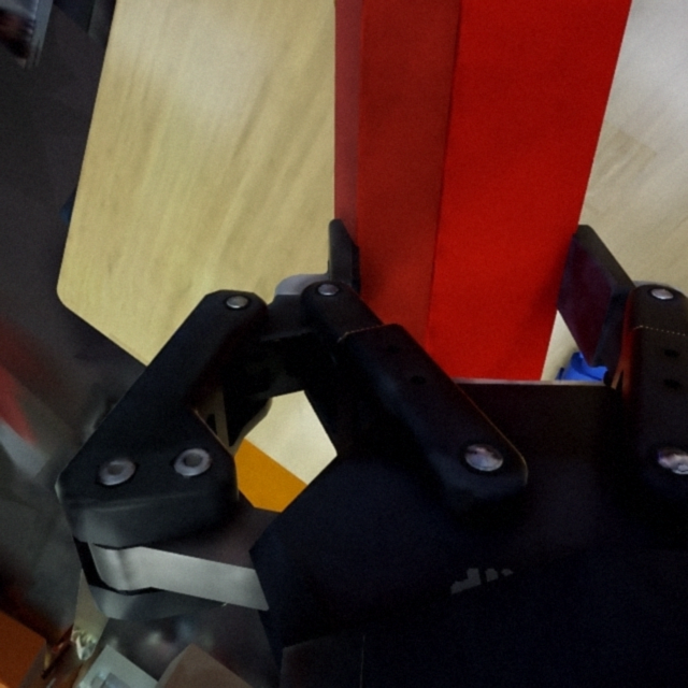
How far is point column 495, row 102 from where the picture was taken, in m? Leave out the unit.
0.136
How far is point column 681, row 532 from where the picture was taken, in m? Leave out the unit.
0.078
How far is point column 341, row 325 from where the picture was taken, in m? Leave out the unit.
0.115
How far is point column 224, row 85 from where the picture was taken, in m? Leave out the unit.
0.461
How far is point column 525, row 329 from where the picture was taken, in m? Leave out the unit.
0.173
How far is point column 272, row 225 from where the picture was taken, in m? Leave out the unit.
0.514
